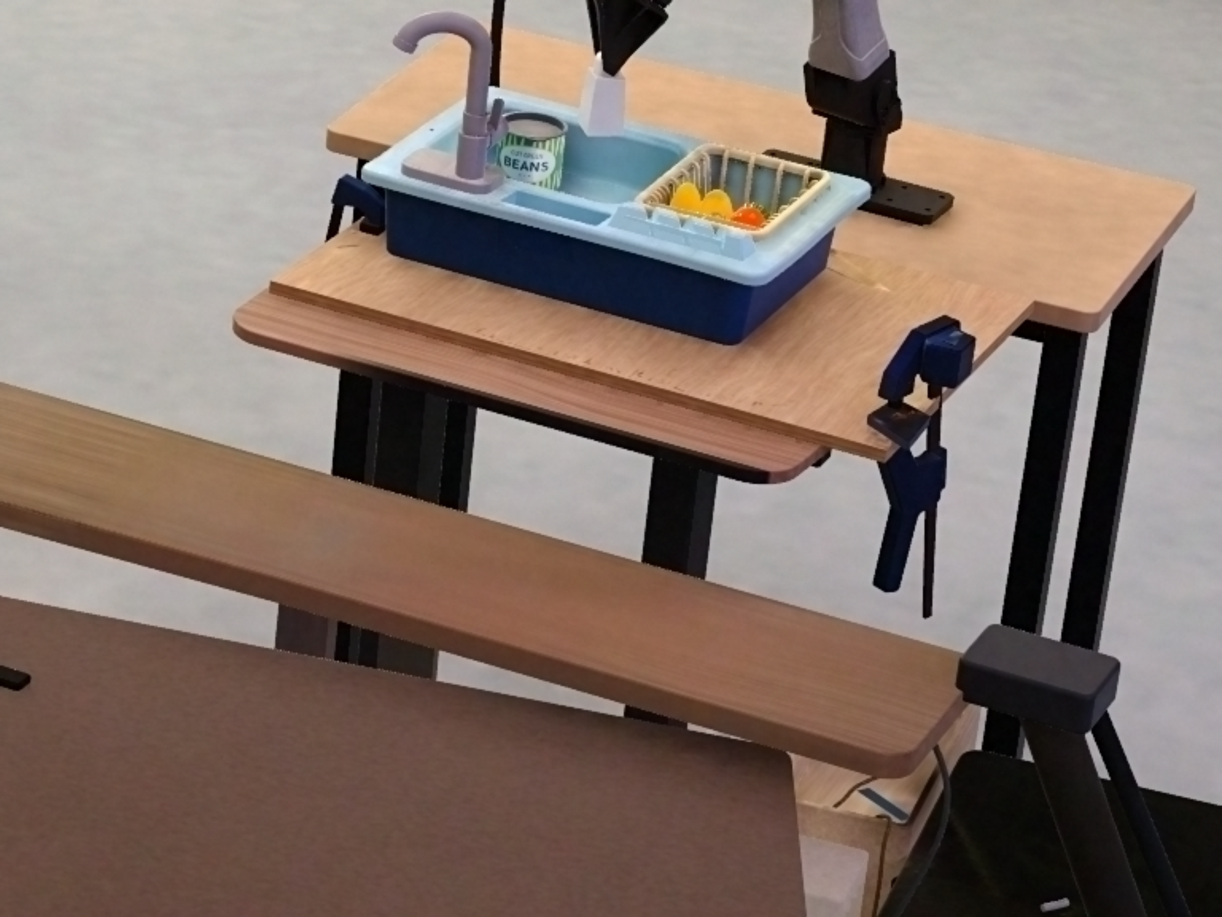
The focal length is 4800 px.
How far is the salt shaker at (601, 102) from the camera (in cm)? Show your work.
Actual size ≈ 6.8 cm
Endpoints: (601, 63), (601, 136)
Size in the image = 136 − 63 = 73 px
Distance from the camera = focal length × actual size ÷ size in the image = 4800 × 6.8 ÷ 73 = 447.1 cm
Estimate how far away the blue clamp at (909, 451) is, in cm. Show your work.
Actual size ≈ 25.3 cm
Endpoints: (887, 592), (931, 320)
Size in the image = √((931 − 887)² + (592 − 320)²) = 276 px
Distance from the camera = focal length × actual size ÷ size in the image = 4800 × 25.3 ÷ 276 = 440.0 cm
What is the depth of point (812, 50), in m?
4.625
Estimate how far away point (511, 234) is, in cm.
428.4
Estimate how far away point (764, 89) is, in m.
4.968
